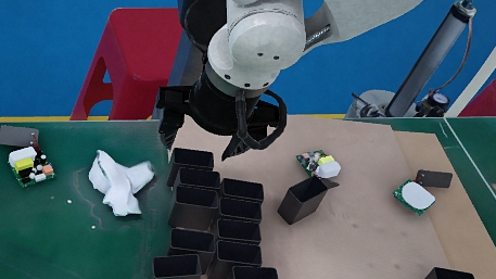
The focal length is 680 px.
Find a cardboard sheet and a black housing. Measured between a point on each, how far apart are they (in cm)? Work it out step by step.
Cardboard sheet: pixel (472, 255), depth ≈ 95.4 cm
Black housing: pixel (176, 162), depth ≈ 92.1 cm
Gap in the image plane ≈ 43.9 cm
Depth gap = 95.4 - 92.1 = 3.3 cm
Total distance = √(gap in the image plane² + depth gap²) = √(43.9² + 3.3²) = 44.0 cm
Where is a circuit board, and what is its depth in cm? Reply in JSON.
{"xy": [405, 193], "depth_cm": 98.3}
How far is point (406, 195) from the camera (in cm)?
98.0
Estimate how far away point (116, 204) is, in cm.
86.5
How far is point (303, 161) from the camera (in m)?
0.99
